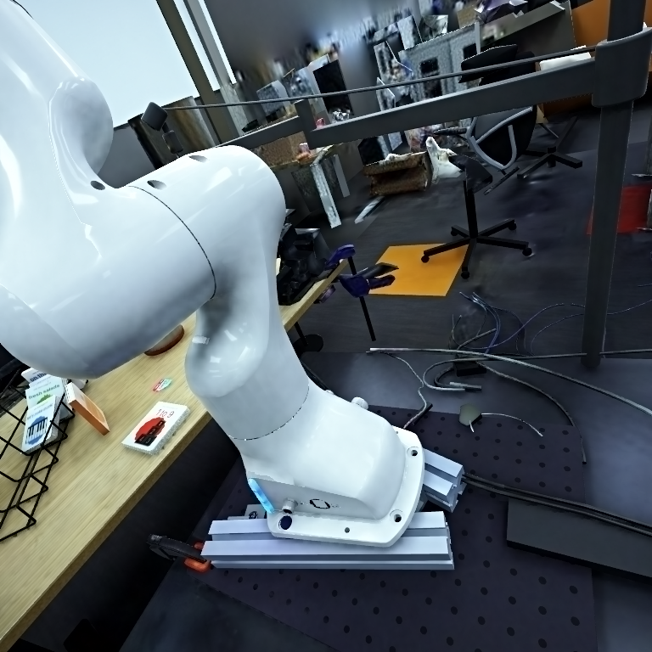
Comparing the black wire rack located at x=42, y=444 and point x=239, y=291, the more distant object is the black wire rack located at x=42, y=444.
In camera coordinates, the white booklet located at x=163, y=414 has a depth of 70 centimeters.
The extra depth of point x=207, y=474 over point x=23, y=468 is 82 centimeters.
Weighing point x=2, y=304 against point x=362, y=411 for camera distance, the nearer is point x=2, y=304.
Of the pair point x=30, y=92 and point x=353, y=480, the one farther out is point x=353, y=480.
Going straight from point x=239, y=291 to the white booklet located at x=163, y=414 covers 49 centimeters.
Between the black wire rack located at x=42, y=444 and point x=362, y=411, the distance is 63 centimeters.
